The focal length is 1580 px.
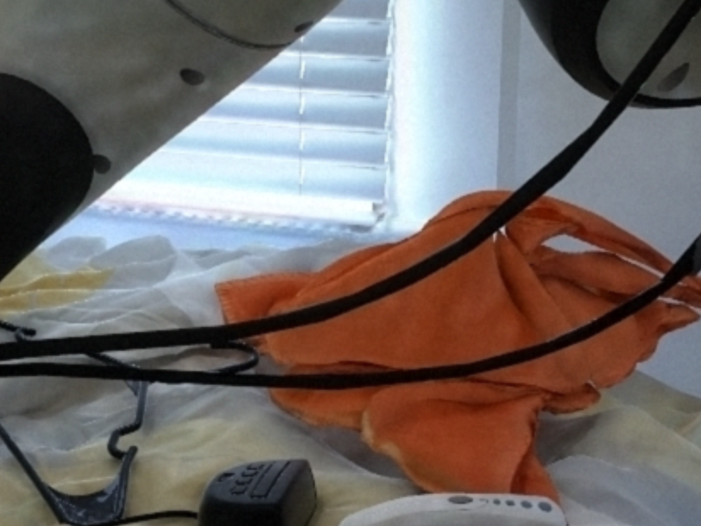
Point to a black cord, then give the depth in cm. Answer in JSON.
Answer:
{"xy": [157, 514], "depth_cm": 102.2}

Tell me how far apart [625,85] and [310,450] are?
2.477 feet

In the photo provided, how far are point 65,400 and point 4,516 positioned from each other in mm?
212

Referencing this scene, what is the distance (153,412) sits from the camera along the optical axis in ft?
4.001

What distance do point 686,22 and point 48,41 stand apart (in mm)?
203

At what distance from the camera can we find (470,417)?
3.684ft

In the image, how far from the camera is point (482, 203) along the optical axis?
121.6 centimetres

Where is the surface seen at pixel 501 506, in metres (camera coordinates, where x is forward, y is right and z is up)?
(0.946, 0.090, -0.146)

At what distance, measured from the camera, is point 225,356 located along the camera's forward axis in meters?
1.356

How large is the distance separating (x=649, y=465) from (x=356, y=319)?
24.1 cm

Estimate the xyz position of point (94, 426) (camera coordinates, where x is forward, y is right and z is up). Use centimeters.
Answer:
(121.7, -19.8, -12.6)

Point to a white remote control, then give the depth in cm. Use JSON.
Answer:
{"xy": [402, 521], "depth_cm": 93.3}

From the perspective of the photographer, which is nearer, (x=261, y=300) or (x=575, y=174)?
(x=261, y=300)

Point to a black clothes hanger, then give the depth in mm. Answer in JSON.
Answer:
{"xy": [111, 499], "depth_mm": 1053}

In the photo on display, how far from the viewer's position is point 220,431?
1170 mm

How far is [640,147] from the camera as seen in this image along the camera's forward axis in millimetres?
1911

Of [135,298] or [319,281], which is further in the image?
[135,298]

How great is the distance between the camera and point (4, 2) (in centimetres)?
50.5

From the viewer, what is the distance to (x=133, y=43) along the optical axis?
0.507 meters

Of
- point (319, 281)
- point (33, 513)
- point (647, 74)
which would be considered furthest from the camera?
point (319, 281)
